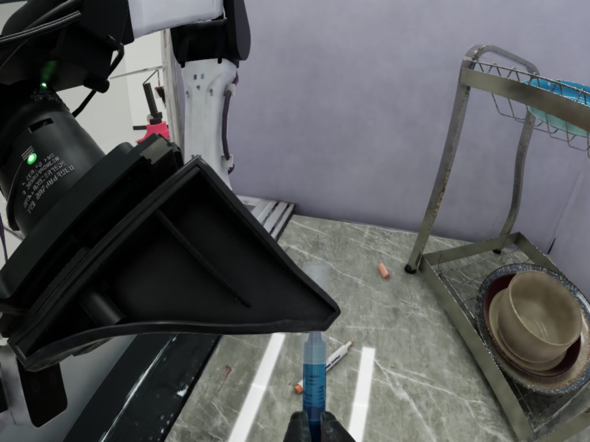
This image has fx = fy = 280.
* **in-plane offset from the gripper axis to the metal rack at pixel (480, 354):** 25.4 cm right and 18.2 cm down
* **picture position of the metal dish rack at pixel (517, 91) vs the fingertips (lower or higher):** higher
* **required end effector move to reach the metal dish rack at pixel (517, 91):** 23.5 cm right, 15.5 cm up and 18.9 cm forward
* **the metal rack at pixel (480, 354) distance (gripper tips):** 34.3 cm
